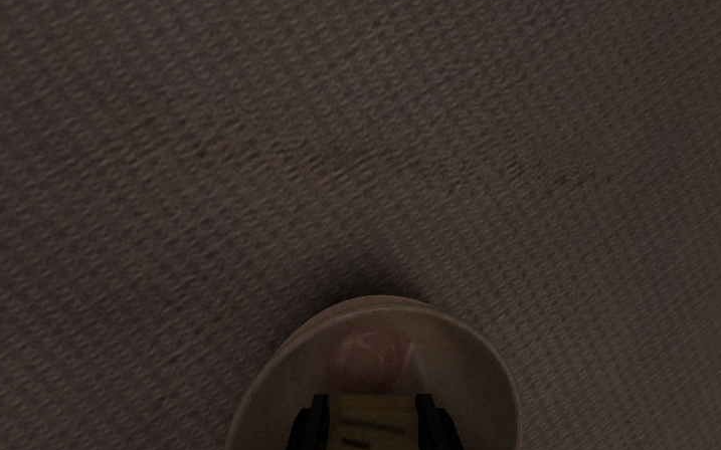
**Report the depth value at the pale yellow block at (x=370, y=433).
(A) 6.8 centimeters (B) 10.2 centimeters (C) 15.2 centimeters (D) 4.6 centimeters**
(B) 10.2 centimeters

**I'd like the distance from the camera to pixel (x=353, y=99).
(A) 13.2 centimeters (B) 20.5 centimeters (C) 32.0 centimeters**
(A) 13.2 centimeters

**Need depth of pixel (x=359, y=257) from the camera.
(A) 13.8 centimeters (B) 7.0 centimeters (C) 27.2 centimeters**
(A) 13.8 centimeters

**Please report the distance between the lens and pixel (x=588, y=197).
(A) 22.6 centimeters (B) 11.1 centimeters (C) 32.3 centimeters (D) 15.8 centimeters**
(D) 15.8 centimeters

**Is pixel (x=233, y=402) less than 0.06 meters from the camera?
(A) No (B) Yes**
(A) No

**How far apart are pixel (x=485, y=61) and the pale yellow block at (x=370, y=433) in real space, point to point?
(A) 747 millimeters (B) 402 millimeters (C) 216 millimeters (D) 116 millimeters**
(C) 216 millimeters

